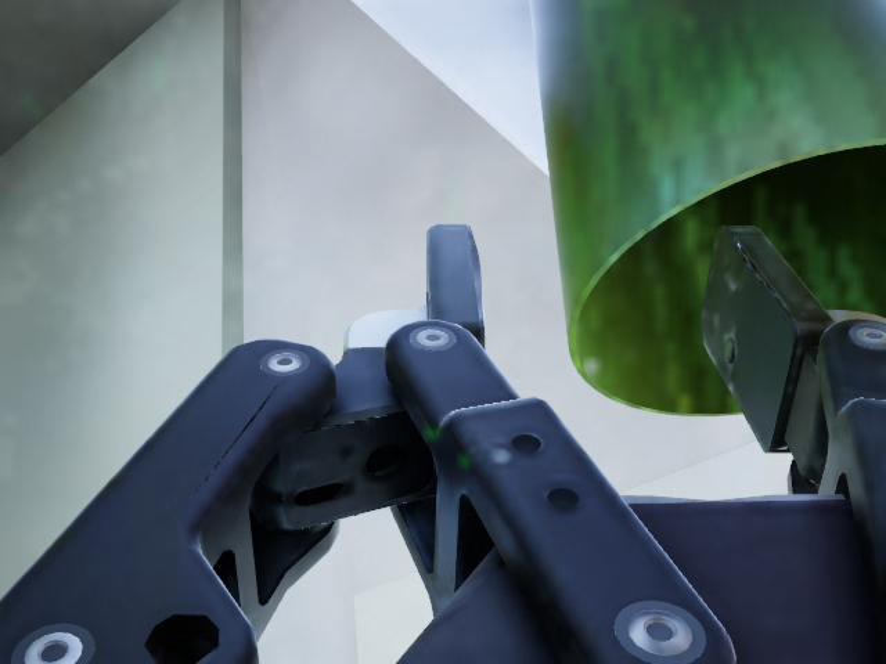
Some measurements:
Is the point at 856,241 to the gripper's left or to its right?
right
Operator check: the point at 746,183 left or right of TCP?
right
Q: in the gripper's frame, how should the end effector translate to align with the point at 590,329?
0.002 m to the right; 0.014 m down
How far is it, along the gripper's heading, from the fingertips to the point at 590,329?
0.006 m
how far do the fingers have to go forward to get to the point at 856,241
0.024 m
